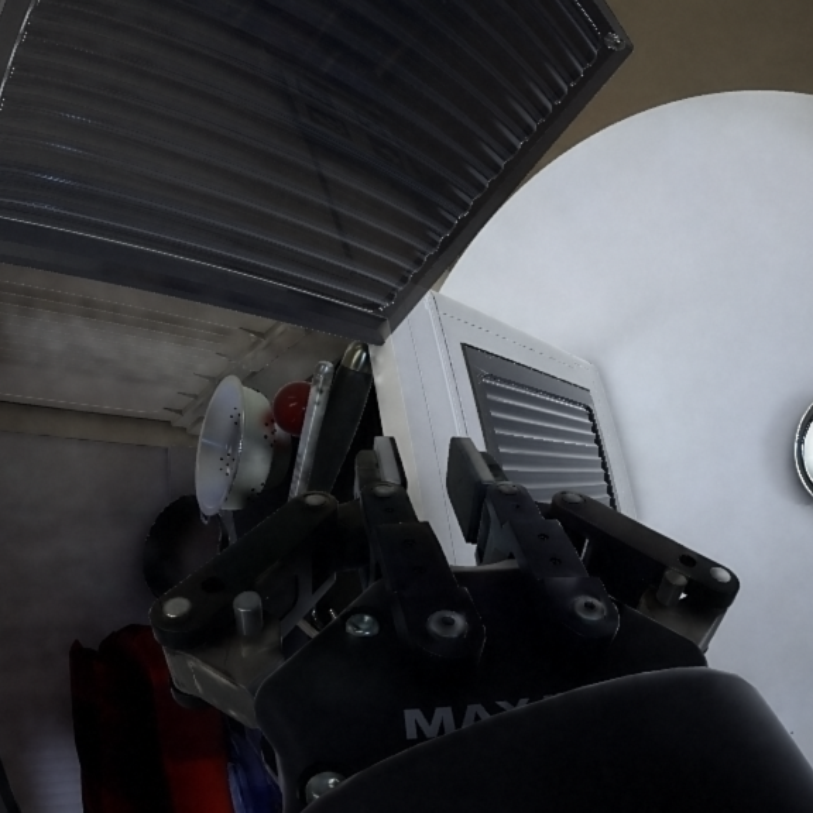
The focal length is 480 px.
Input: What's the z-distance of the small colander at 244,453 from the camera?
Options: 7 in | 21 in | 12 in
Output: 12 in
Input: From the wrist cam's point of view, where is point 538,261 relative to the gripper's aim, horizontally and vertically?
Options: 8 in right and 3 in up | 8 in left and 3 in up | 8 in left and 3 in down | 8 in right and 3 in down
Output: 8 in right and 3 in up
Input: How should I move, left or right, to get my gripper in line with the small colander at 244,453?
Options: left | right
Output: left
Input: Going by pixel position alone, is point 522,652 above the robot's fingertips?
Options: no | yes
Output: no
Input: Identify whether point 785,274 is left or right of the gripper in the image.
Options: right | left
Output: right
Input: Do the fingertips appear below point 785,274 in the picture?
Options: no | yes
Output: yes
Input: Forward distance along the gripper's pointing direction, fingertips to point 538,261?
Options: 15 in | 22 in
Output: 15 in
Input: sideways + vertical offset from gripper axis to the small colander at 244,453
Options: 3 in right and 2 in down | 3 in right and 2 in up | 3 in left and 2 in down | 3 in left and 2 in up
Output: 3 in left and 2 in down
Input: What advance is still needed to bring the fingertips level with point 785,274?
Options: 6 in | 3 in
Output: 6 in
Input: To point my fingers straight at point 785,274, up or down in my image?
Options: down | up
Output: up
